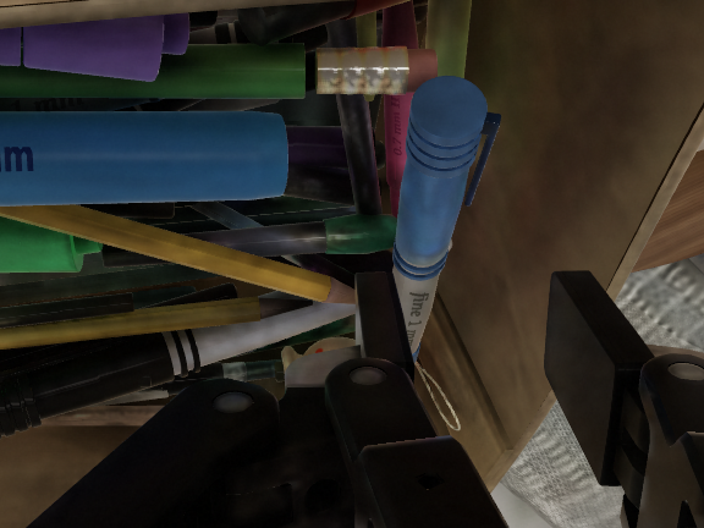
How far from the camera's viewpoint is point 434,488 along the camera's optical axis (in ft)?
0.31

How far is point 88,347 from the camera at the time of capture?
0.25m

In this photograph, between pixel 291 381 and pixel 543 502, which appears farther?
pixel 543 502

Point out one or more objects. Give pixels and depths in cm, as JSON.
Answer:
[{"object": "blue highlighter", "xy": [4, 170], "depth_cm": 15.8}, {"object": "marker", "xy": [435, 121], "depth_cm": 15.8}, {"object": "yellow pencil", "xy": [224, 258], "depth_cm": 22.2}]

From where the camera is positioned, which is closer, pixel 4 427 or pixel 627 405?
pixel 627 405

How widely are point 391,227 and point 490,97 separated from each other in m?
0.04

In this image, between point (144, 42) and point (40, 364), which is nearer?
point (144, 42)

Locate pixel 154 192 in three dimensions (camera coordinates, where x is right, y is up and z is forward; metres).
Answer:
(-0.037, 0.013, 0.168)

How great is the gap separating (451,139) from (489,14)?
81 mm

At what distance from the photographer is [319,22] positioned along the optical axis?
0.548 feet

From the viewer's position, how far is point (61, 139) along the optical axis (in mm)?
160

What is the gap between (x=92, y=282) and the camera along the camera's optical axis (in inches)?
11.09

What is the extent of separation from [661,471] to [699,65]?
3.11 inches

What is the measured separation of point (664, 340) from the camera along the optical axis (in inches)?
40.71

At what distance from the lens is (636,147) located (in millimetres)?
183

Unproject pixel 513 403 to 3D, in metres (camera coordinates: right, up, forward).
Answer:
(0.046, -0.040, 0.261)

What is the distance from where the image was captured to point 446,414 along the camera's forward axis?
0.976ft

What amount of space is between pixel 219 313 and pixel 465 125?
11.7cm
